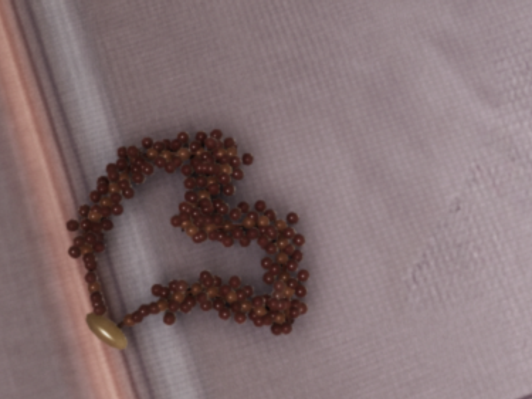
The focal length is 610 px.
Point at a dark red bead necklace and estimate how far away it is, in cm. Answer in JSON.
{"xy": [82, 247], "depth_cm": 11.8}
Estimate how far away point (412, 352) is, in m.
0.123
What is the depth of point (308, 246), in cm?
12.5
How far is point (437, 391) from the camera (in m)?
0.122
